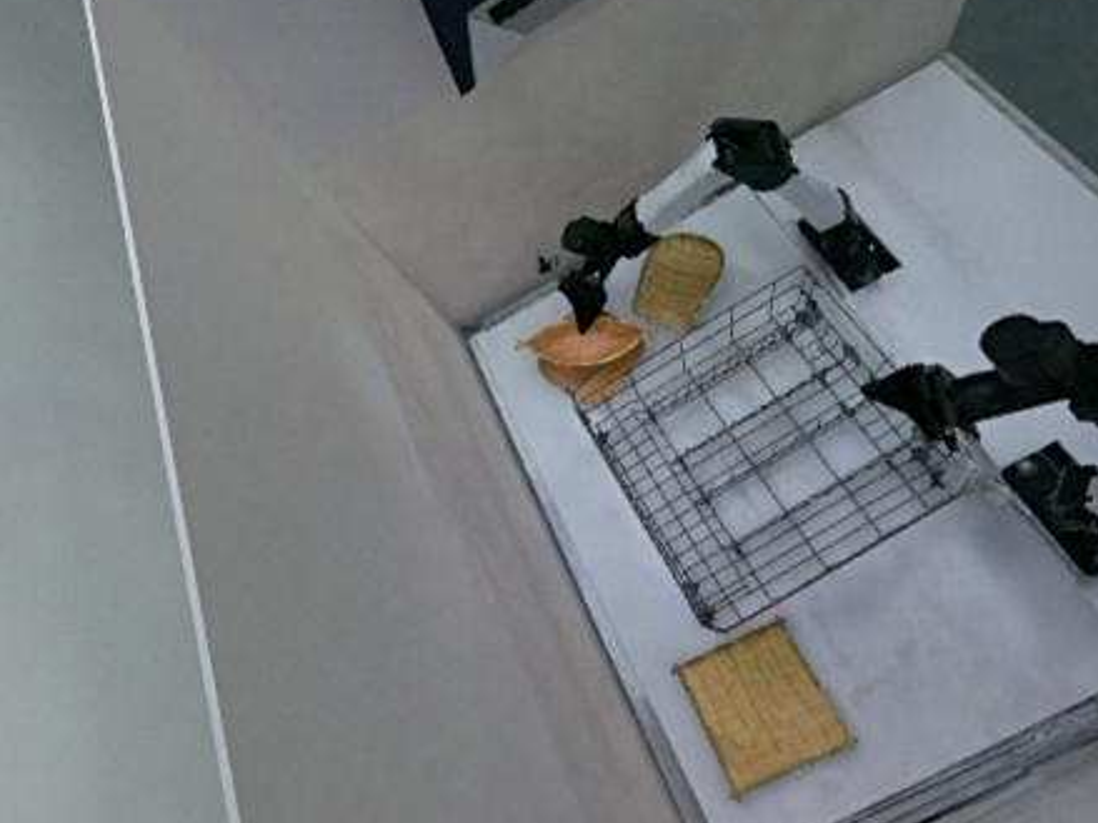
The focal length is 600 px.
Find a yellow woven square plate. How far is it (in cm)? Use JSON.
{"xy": [776, 726], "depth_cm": 99.4}
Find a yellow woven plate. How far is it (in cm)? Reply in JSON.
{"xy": [669, 278], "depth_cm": 131.2}
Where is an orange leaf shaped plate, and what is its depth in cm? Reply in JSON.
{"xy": [559, 348], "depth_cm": 126.7}
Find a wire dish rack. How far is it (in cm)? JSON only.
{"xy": [809, 303], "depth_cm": 113.7}
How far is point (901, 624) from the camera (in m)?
1.004
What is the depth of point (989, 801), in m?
0.915
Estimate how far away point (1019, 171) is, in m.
1.197
